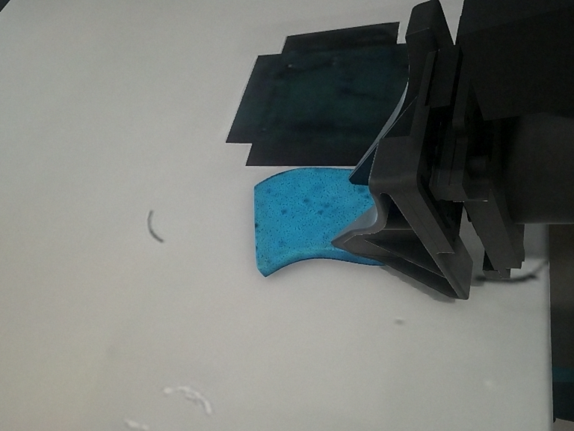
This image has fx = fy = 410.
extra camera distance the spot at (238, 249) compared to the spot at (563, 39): 22 cm
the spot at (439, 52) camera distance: 15 cm
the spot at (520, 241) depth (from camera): 18 cm
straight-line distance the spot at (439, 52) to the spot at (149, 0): 49 cm
